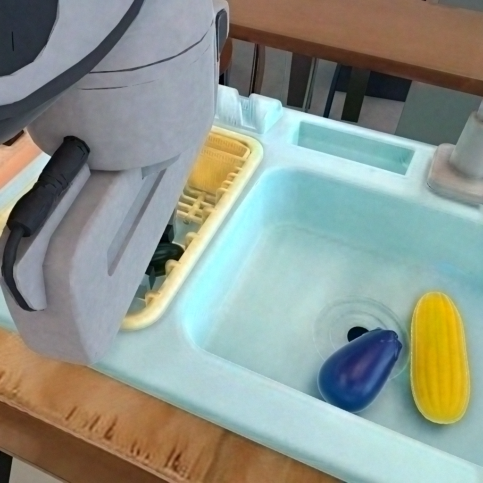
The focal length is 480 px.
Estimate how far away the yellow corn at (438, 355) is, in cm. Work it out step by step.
Physical span ≈ 8.5 cm
Opposite edges: (435, 292), (442, 423)
Span in pixels = √((442 - 435)² + (423 - 292)²) = 131 px
Depth = focal length × physical span / span in pixels = 480 × 8.5 / 131 = 31.1 cm
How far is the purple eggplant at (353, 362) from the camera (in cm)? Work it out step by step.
Physical span ≈ 3.4 cm
Opposite edges: (334, 351), (386, 382)
Span in pixels = √((386 - 334)² + (382 - 351)²) = 61 px
Depth = focal length × physical span / span in pixels = 480 × 3.4 / 61 = 26.8 cm
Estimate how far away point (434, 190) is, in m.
0.34
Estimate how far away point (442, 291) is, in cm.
35.7
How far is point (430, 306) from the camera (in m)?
0.31
